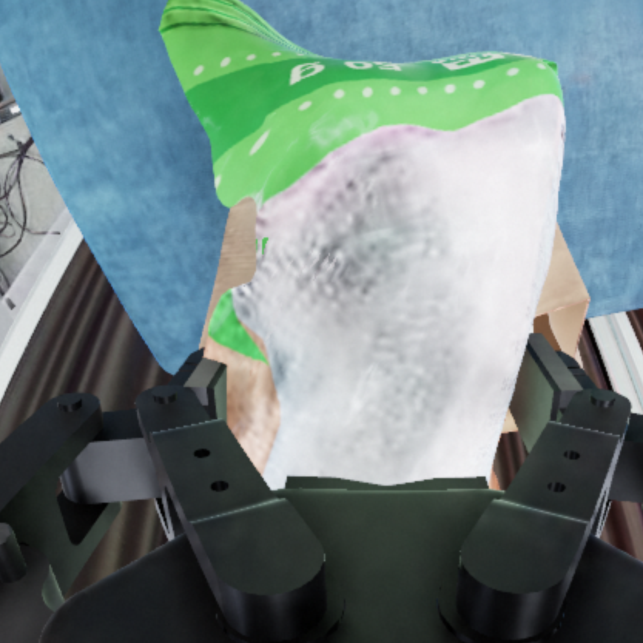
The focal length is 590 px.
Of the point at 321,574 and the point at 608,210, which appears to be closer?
the point at 321,574

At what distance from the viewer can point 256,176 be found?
0.108m

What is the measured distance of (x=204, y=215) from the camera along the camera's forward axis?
557 millimetres

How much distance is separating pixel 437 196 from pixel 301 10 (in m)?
0.380

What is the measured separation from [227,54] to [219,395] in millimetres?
71

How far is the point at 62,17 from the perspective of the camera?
1.362ft

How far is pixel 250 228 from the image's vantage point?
385 millimetres

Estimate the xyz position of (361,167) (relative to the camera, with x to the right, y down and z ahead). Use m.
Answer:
(0.007, -0.028, 0.102)

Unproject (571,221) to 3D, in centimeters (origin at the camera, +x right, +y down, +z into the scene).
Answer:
(24.6, -9.8, 53.9)

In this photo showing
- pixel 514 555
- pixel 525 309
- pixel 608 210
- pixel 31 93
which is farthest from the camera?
pixel 608 210

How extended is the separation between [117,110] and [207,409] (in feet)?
1.448

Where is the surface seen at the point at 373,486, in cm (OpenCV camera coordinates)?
(0.8, 2.5, 8.7)

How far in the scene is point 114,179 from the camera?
0.531m

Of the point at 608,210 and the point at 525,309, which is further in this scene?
the point at 608,210

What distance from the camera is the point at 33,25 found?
16.50 inches

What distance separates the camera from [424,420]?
4.63 inches

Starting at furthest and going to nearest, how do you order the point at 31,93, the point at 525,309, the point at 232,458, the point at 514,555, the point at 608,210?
1. the point at 608,210
2. the point at 31,93
3. the point at 525,309
4. the point at 232,458
5. the point at 514,555

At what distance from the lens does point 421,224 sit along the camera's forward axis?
0.333ft

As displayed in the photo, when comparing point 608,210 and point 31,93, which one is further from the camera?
point 608,210

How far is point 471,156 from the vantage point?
0.325ft

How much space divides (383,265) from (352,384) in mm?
25

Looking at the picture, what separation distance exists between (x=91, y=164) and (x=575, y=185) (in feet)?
1.514

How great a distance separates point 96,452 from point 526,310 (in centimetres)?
8.8
